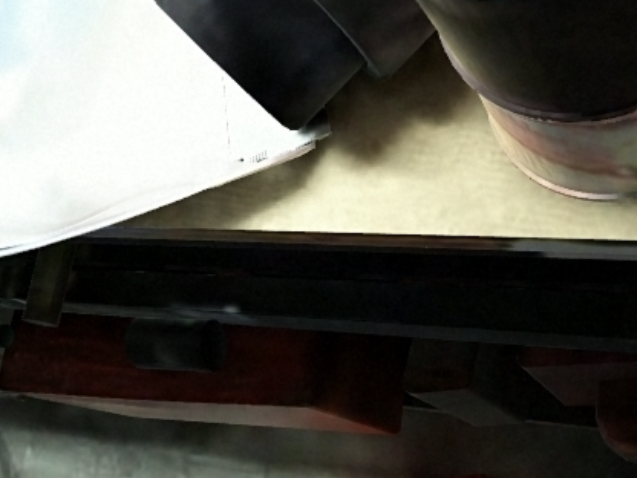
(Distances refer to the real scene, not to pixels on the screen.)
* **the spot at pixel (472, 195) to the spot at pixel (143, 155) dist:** 14.5 cm.
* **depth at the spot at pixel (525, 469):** 118.1 cm.
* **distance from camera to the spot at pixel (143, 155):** 38.7 cm.
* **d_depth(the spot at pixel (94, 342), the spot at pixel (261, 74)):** 65.2 cm.
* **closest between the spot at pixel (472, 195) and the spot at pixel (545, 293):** The spot at pixel (472, 195).
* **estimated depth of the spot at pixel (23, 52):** 43.8 cm.
